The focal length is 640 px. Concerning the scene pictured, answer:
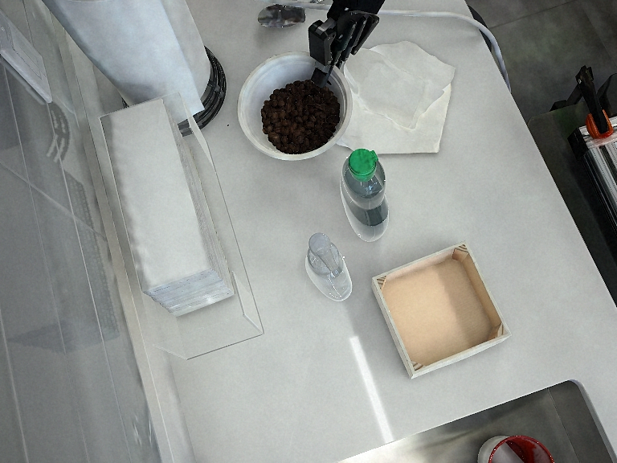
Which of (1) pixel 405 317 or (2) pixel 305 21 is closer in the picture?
(1) pixel 405 317

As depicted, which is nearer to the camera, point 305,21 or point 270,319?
point 270,319

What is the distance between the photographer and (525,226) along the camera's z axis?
89.2cm

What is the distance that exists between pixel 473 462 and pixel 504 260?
0.319 meters

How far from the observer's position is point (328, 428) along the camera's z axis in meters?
0.833

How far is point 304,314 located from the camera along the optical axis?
0.879 meters

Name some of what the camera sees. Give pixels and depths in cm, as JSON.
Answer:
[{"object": "wooden box", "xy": [443, 287], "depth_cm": 87.1}, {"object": "dish soap bottle", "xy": [365, 202], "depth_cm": 74.6}, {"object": "clear bottle", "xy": [338, 280], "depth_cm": 79.8}, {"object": "white cable", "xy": [476, 22], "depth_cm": 96.8}]

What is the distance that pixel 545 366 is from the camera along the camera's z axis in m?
0.836

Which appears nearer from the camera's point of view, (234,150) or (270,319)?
(270,319)

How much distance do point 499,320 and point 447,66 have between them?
1.299ft

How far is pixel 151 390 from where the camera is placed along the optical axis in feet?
2.507

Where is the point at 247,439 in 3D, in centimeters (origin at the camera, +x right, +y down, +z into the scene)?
(-8.0, 27.0, 83.7)

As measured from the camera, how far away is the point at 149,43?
2.458 feet

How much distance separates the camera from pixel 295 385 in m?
0.852

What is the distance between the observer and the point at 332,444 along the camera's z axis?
827 millimetres

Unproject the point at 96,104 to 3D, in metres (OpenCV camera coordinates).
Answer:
(-0.316, -0.189, 0.961)

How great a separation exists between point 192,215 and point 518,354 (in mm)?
458

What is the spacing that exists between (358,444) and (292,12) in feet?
2.153
